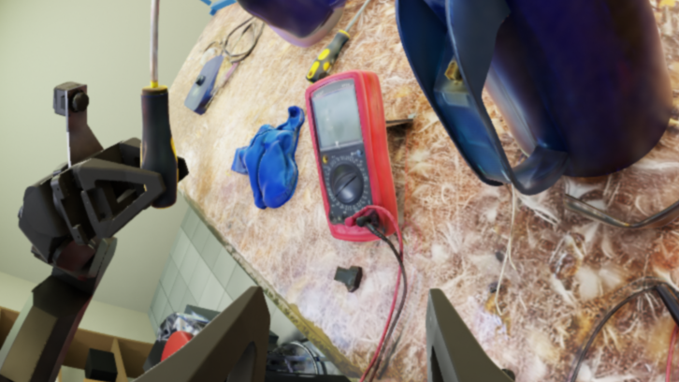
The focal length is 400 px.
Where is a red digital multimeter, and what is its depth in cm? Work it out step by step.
Location: (343, 181)
Opposite edges: (351, 69), (382, 239)
Apparent size = sqrt((382 - 351)^2 + (239 - 69)^2) = 173 px
Real size: about 16.8 cm
Depth = focal length * real size / apparent size = 400 * 16.8 / 173 = 38.8 cm
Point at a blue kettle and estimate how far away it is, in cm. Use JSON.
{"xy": [309, 1], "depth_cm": 59.4}
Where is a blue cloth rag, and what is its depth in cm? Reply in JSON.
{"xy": [271, 165], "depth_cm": 56.1}
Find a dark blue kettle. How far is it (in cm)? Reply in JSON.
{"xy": [584, 79], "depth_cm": 20.7}
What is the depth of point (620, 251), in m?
0.269
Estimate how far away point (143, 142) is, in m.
0.260
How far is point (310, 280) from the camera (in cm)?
47.7
